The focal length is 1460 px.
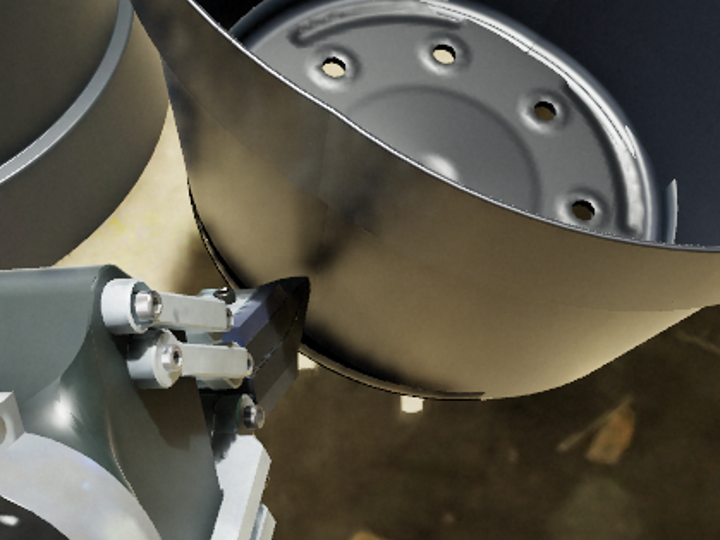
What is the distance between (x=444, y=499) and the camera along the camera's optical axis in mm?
452

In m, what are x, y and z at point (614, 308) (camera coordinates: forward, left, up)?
(0.319, -0.056, -0.008)

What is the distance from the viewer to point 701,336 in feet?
1.59

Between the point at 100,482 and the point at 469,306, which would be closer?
the point at 100,482

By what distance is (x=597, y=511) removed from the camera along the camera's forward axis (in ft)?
1.47

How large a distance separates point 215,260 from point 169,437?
15.1 cm

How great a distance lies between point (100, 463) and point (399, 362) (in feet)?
0.54

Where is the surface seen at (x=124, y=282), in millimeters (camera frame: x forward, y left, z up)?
(264, 42, -2)

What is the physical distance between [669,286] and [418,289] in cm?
6.8

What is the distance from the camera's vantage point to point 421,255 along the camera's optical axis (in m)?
0.31

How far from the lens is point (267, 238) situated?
14.97 inches

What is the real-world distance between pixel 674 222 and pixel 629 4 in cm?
7.2

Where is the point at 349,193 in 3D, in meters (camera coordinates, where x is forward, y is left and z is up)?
(0.306, 0.002, 0.016)

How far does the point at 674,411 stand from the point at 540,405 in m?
0.04

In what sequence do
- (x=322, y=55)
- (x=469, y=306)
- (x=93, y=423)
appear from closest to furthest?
(x=93, y=423) → (x=469, y=306) → (x=322, y=55)

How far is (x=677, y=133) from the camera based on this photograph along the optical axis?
0.47 metres

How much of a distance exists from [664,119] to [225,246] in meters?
0.15

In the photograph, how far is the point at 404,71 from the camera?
48.4 cm

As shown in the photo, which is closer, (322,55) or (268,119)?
(268,119)

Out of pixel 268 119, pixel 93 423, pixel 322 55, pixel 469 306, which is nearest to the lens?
pixel 93 423

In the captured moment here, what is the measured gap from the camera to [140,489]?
0.27m

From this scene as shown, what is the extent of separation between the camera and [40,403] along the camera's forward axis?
0.845 feet
